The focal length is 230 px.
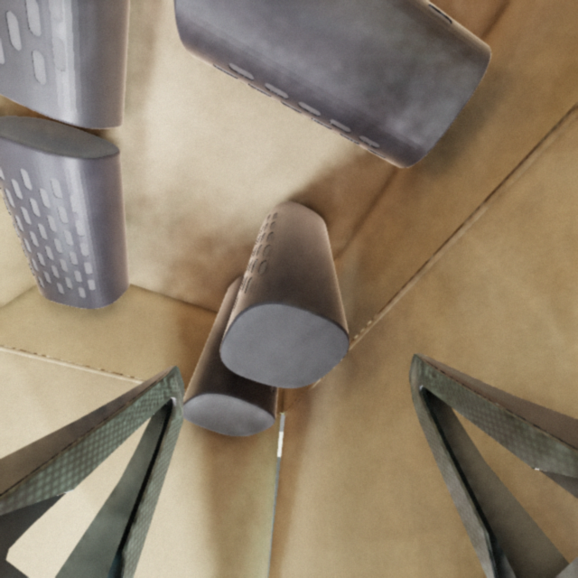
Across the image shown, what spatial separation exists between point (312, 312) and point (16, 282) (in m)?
0.412

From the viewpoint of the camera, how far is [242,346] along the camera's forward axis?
174 millimetres

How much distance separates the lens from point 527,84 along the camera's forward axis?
151 millimetres

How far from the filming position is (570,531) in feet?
0.243

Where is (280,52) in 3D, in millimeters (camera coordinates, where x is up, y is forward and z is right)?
(157, 154, -6)

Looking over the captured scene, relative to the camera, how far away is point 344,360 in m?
0.245

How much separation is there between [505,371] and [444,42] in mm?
201

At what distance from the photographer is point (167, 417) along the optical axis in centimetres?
8.6

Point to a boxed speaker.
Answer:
(305, 339)

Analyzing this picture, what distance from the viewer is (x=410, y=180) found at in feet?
0.794

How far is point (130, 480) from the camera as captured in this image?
7.2cm

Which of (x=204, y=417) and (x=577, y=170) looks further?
(x=204, y=417)

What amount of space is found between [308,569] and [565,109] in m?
0.343

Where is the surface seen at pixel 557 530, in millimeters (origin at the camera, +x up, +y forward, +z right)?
(-80, 76, 89)

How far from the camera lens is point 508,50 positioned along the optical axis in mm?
176

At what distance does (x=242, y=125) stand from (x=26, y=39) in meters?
0.162

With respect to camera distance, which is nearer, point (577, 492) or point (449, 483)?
point (577, 492)

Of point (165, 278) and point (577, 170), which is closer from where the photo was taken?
point (577, 170)
